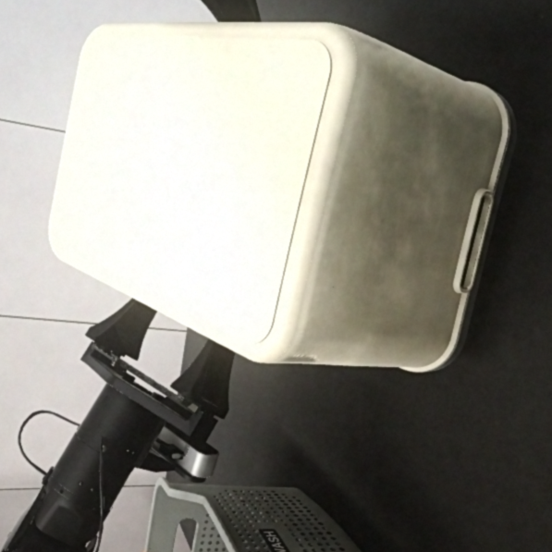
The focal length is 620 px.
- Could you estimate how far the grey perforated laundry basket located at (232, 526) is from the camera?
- Around 0.67 m.
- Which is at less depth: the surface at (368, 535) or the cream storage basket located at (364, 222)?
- The cream storage basket located at (364, 222).
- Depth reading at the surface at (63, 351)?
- Around 1.37 m.
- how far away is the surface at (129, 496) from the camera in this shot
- Around 1.46 m.
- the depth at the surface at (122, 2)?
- Around 1.31 m.
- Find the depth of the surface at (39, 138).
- Around 1.28 m.
